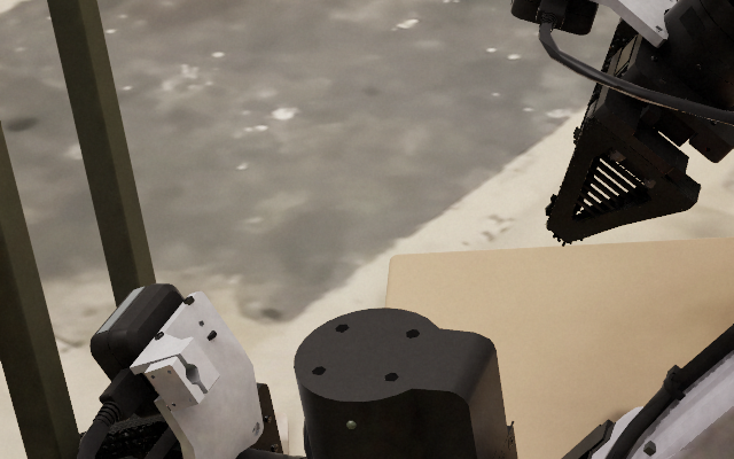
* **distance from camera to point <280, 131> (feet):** 4.5
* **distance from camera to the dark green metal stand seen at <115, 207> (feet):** 3.2
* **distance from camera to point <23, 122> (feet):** 4.7
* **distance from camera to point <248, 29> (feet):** 5.0
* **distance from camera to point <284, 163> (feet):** 4.4
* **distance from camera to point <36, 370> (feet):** 2.5
